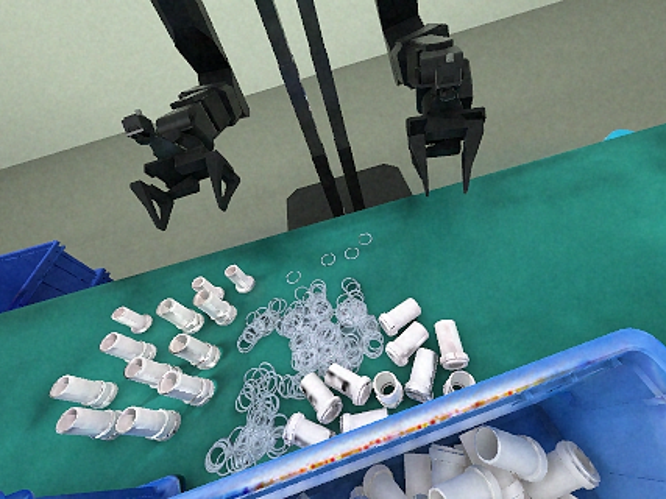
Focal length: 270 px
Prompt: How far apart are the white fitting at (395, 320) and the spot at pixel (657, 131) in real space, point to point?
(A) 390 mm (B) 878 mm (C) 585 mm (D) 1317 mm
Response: (C) 585 mm

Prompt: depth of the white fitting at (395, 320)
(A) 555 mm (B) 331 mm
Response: (B) 331 mm

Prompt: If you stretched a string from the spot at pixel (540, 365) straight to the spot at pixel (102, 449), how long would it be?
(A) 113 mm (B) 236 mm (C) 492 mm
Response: (C) 492 mm

